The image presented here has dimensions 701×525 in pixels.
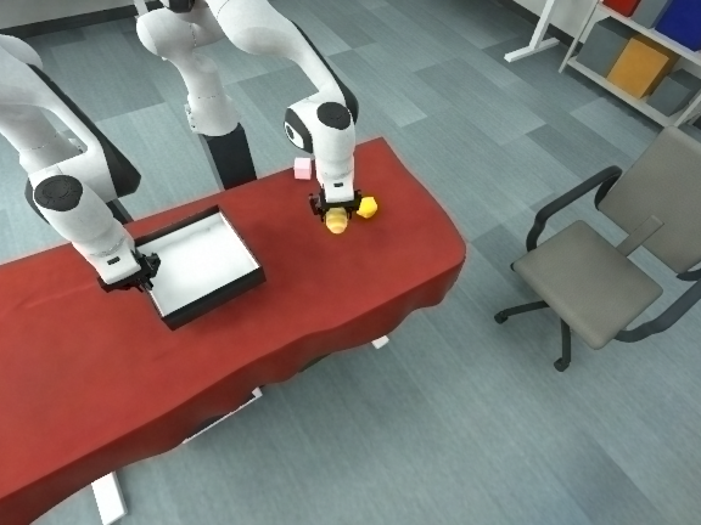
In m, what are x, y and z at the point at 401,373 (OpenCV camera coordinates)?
(0.234, 0.505, 1.688)

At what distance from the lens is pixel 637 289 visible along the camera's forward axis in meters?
1.506

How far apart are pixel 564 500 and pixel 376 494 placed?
0.746 meters

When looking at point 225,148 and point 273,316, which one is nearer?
point 273,316

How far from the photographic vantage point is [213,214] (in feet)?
3.579

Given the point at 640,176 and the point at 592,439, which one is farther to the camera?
the point at 592,439

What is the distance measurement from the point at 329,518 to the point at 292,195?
1.185 metres

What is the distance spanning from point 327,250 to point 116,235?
0.532 metres

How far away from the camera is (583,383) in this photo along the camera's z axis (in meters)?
1.666

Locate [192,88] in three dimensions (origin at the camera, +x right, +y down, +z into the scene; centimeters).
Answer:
(-49.9, -55.9, 125.0)

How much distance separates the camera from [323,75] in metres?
0.851

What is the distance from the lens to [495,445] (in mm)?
1529

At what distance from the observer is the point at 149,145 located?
2441 millimetres

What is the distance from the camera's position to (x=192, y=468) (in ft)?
4.898

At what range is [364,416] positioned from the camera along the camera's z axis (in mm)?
1592

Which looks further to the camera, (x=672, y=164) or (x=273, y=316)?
(x=672, y=164)

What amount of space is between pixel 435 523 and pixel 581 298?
1.052m
